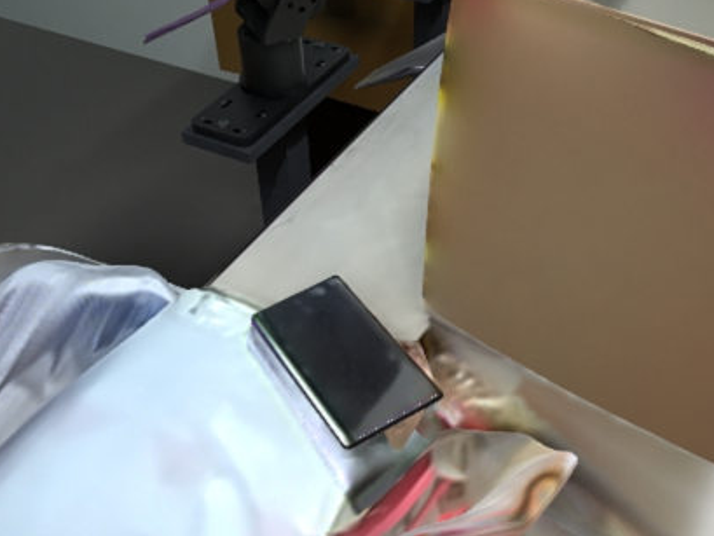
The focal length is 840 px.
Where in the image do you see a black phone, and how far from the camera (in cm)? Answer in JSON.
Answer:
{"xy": [365, 391], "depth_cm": 55.7}

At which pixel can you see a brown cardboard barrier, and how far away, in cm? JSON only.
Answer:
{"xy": [559, 201], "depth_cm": 50.1}

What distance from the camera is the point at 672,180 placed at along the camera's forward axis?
44.5cm

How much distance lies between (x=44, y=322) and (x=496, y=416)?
408 mm

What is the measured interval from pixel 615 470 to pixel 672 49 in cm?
26.3

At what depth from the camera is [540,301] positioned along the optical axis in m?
0.550

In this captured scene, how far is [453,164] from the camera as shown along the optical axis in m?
0.547

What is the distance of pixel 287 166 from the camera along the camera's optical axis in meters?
0.886

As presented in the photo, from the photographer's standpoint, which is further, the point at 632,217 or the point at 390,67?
the point at 390,67

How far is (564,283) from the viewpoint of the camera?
529mm

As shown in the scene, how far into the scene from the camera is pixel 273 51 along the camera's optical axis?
31.31 inches

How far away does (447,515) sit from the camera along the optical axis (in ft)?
1.515

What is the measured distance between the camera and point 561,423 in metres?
0.559

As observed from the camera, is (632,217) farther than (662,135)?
Yes

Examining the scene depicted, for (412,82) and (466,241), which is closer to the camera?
(466,241)

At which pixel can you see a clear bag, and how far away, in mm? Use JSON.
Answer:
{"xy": [426, 519], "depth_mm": 468}

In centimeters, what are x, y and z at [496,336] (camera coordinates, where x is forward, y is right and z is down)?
(59.6, 9.9, 4.8)

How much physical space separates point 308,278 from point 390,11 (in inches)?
30.15

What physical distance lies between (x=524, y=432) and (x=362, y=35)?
3.127 ft

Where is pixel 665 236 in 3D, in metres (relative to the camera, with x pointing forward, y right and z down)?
(0.464, 0.170, -0.017)
